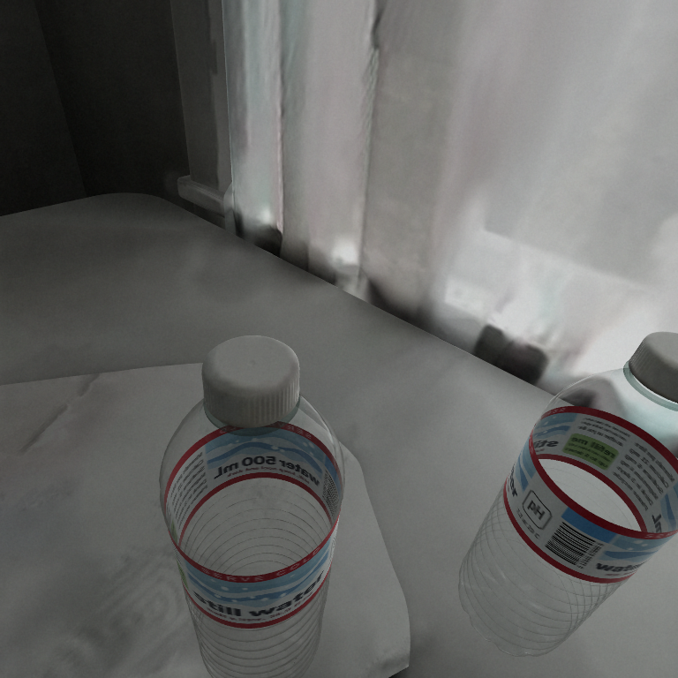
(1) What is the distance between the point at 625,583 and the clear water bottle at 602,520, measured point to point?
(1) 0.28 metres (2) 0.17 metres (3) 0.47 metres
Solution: 2
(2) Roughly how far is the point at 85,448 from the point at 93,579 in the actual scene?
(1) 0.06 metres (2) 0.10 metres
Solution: 2
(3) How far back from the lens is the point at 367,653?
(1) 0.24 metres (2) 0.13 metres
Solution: 1
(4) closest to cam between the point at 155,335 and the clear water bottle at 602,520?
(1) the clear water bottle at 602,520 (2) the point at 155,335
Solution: 1
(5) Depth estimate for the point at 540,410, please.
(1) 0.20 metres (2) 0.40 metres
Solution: 2
